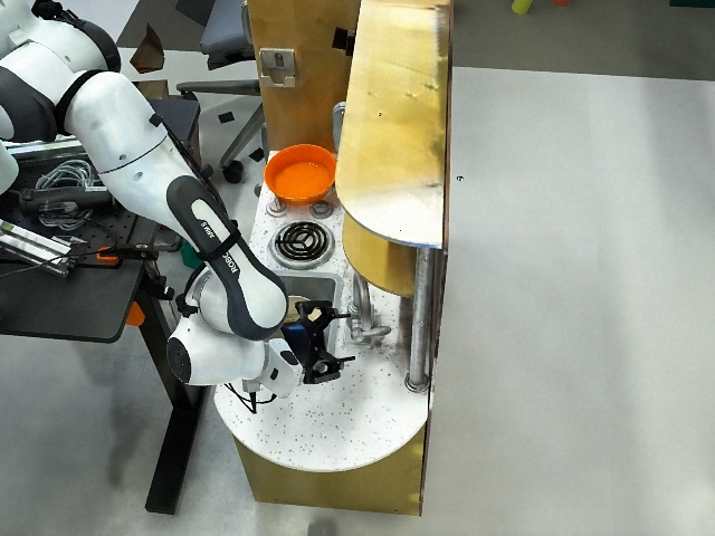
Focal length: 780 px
[INFO] the point at (499, 79) depth value: 2.84 m.
[INFO] the point at (38, 412)/the black cylinder at (29, 201) farther from lens: The point at (38, 412).
[INFO] farther one between the tap spout at (365, 312) and the orange bowl at (286, 171): The orange bowl.
[INFO] the grey cables at (64, 170) z-depth: 1.45 m.
[INFO] the point at (459, 261) z distance from camera: 2.32 m.
[INFO] the point at (362, 226) z distance from camera: 1.10 m.
[INFO] the point at (594, 452) distance to camera: 1.94 m.
[INFO] point-to-point distance the point at (38, 412)–the black cylinder at (29, 201): 0.87 m.
